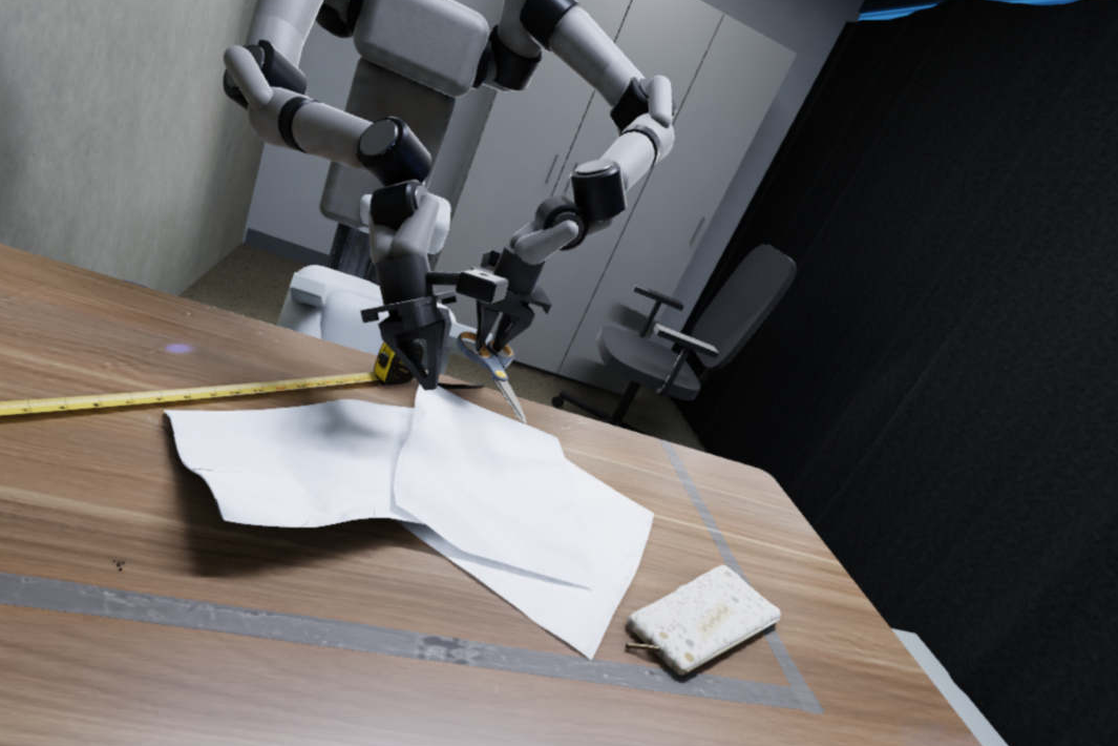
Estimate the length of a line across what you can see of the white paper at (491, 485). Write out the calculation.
Real span ≈ 21.9 cm
Endpoints: (403, 447), (581, 525)
Span in pixels = √((581 - 403)² + (525 - 447)²) = 194 px
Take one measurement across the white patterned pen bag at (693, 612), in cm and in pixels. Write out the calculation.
Real span ≈ 7.5 cm
Endpoints: (679, 587), (717, 655)
Span in pixels = √((717 - 679)² + (655 - 587)²) = 78 px
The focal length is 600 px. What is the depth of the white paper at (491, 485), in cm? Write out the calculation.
Distance = focal length × real span / span in pixels = 600 × 21.9 / 194 = 67.7 cm
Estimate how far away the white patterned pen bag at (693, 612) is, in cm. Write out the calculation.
Distance = focal length × real span / span in pixels = 600 × 7.5 / 78 = 57.7 cm
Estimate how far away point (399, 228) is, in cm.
63.6
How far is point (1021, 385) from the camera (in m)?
1.789
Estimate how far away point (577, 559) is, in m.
0.624
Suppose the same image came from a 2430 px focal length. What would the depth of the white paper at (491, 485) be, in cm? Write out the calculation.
Distance = focal length × real span / span in pixels = 2430 × 21.9 / 194 = 274.3 cm
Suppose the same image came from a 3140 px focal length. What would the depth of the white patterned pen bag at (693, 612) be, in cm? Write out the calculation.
Distance = focal length × real span / span in pixels = 3140 × 7.5 / 78 = 301.9 cm
